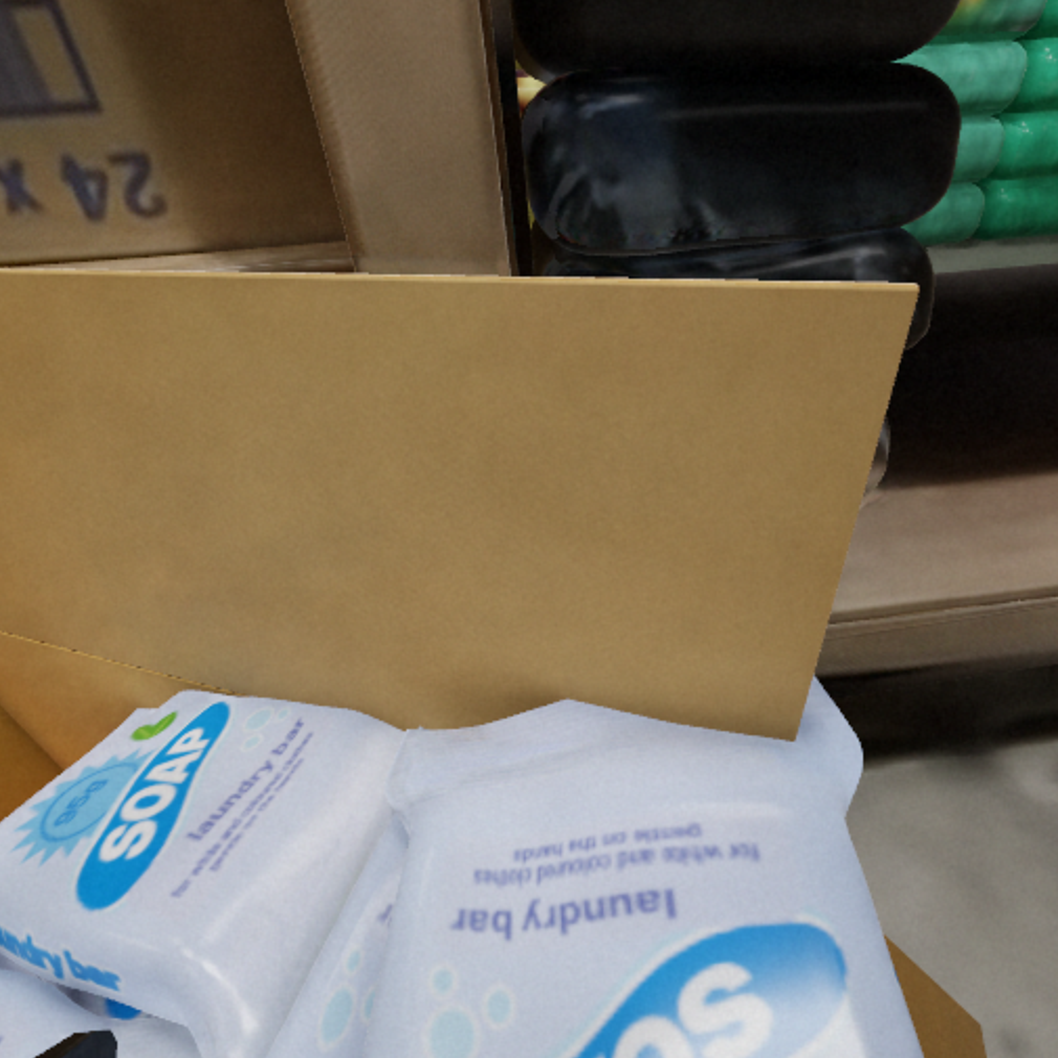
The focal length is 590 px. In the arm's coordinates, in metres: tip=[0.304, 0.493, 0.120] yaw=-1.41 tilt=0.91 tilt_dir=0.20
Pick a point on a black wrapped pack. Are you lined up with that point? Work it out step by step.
Black wrapped pack: at (864, 124)
Where the gripper would land, going straight down: (634, 1040)
Gap right in the image ~ 0.118 m
Gap up in the image ~ 0.273 m
Image right, in the arm's axes = (cos(yaw), sin(yaw)) = (cos(-1.41), sin(-1.41)) = (0.160, -0.987)
Image up, in the arm's axes = (-sin(yaw), cos(yaw)) = (0.987, 0.160)
Move = gap right * image right + gap up * image up = 0.118 * (0.160, -0.987) + 0.273 * (0.987, 0.160) = (0.288, -0.073) m
New position = tip + move = (0.304, 0.493) + (0.288, -0.073) = (0.592, 0.420) m
Distance to move = sqrt(0.288**2 + (-0.073)**2) = 0.297 m
Lined up (within 0.02 m)? 0.297 >= 0.02, so no
